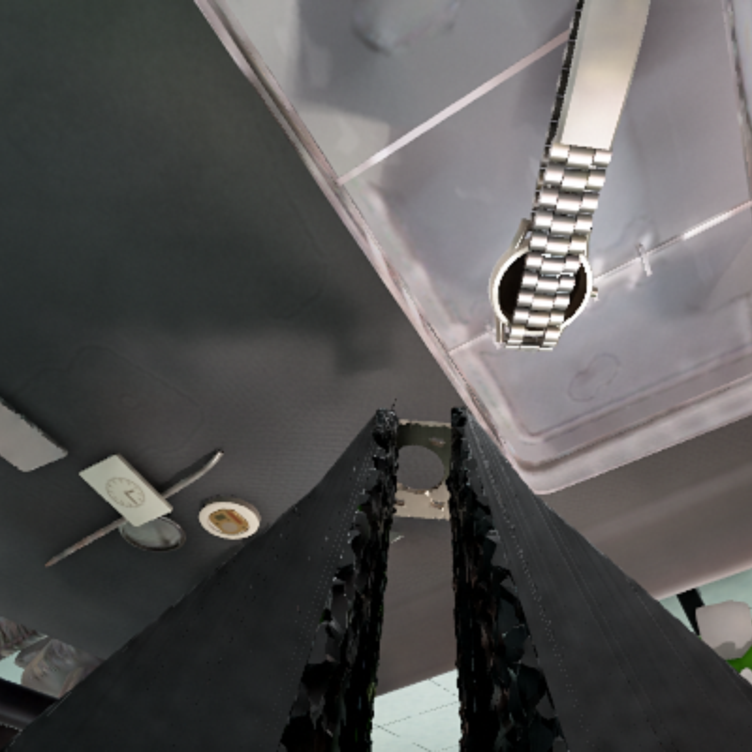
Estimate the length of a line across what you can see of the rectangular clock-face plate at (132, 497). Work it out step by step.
Real span ≈ 2.8 cm
Opposite edges: (97, 462), (154, 518)
Span in the image = √((154 − 97)² + (518 − 462)²) = 80 px
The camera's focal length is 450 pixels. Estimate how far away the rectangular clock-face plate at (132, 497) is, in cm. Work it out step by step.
Distance from the camera = focal length × real span ÷ span in the image = 450 × 2.8 ÷ 80 = 15.8 cm
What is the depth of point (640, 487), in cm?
17.9
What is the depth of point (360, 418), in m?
0.152
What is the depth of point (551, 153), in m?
0.098
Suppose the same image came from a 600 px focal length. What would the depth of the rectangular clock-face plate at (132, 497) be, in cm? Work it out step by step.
Distance from the camera = focal length × real span ÷ span in the image = 600 × 2.8 ÷ 80 = 21.0 cm
